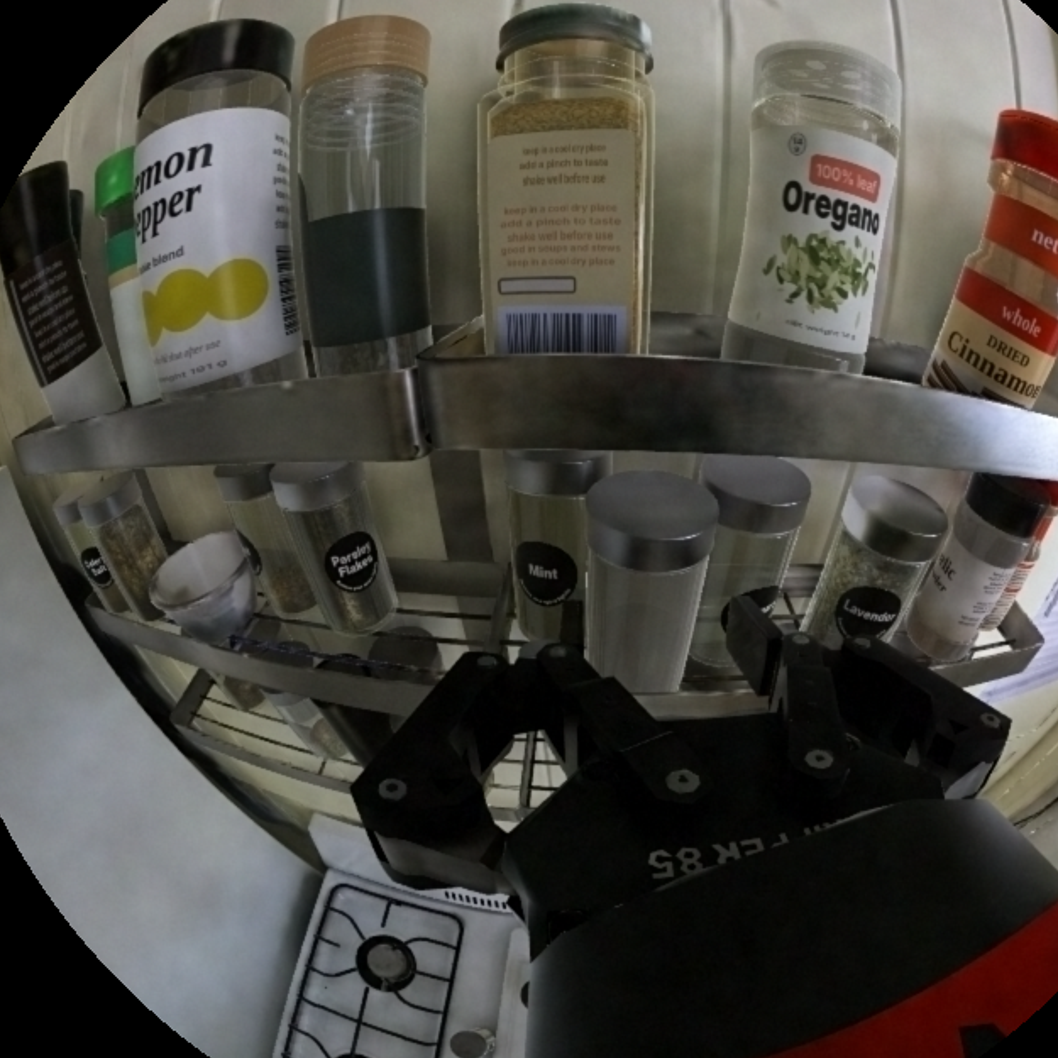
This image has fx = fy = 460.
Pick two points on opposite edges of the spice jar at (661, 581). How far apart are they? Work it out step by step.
Actual span ≈ 4.1 cm
Endpoints: (586, 577), (704, 584)
Span in pixels = sqrt((704 - 586)^2 + (584 - 577)^2) = 118 px
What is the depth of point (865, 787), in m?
0.06
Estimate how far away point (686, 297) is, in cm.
17.1
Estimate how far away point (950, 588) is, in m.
0.18
